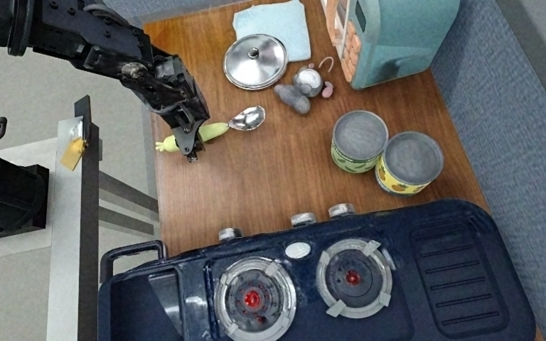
[request] Edge to edge, how wide is the silver pot lid near (255, 50), in cm?
[reply] 9.9cm.
[request] Which sits closer to the camera, the yellow pineapple can near (405, 191) or the grey plush mouse near (303, 82), in this frame?
[reply] The yellow pineapple can.
